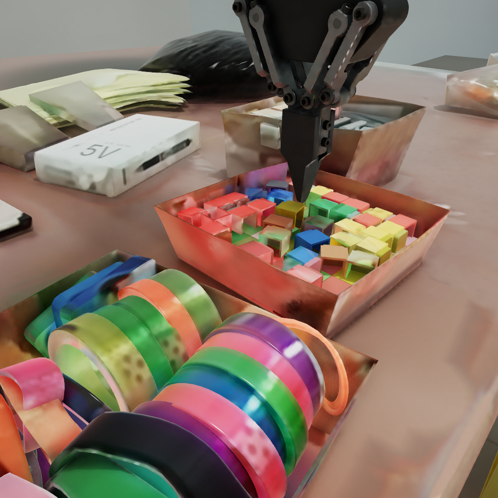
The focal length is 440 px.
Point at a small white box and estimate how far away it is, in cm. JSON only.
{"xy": [130, 161], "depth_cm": 38.4}
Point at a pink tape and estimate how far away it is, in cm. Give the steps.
Position in the image: (245, 447)
Endpoints: (173, 383), (286, 487)
Apparent size = √((286 − 173)² + (487 − 383)²) = 154 px
True size ≈ 4.5 cm
Depth = focal length × true size / apparent size = 440 × 4.5 / 154 = 12.9 cm
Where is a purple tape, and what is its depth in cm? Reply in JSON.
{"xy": [290, 350], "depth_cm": 15.3}
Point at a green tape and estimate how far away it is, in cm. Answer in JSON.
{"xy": [295, 426], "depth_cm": 13.8}
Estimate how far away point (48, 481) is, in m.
0.127
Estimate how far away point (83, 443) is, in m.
0.118
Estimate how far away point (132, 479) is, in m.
0.110
